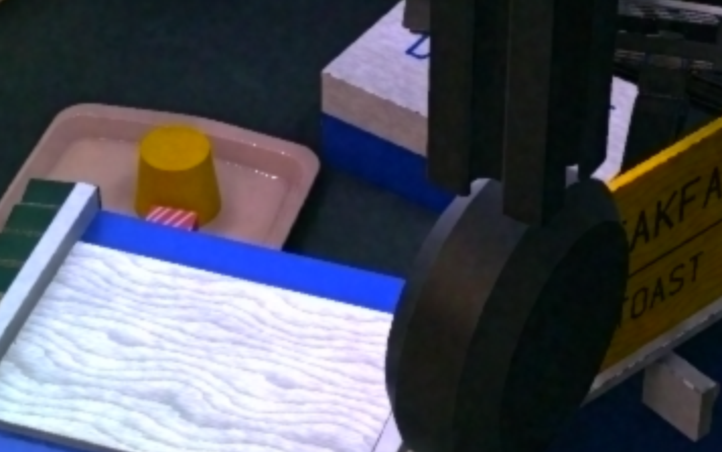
**Estimate the distance that separates the spot at pixel (286, 185) and the white rectangular board @ (295, 400). Report lengths in inches. Round it.**
Approximately 18 inches

**Estimate, in the real 3D scene, the distance from the spot at pixel (483, 252) to the spot at pixel (704, 211). Report lengths in inches. Round it.**
Approximately 30 inches

**Depth estimate for the white rectangular board @ (295, 400), please. Report lengths in inches. Round it.**
Approximately 41 inches

**depth of the spot at pixel (506, 47)
Report lengths in inches. Round it.**
Approximately 15 inches

**Which sits in front relative to the camera, the spot at pixel (286, 185) or the spot at pixel (564, 126)?**
The spot at pixel (564, 126)

**Camera-to-spot at pixel (483, 252) range? Report lengths in inches. Round it.**
Approximately 16 inches

**Which of these is closer to the viewer: the spot at pixel (228, 205) or the spot at pixel (471, 404)?**
The spot at pixel (471, 404)

**Work out how far the spot at pixel (704, 211) is from the camera's viewpoint. Report lengths in inches. Round it.**
Approximately 45 inches

